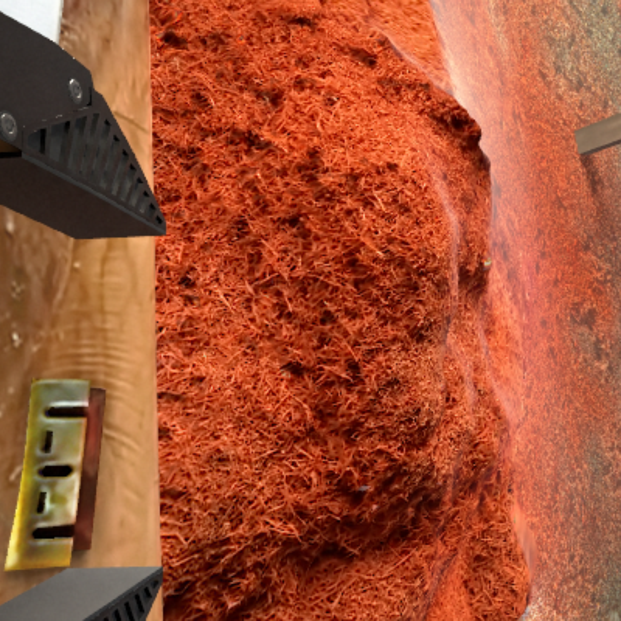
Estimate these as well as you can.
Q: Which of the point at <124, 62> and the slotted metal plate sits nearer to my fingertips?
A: slotted metal plate
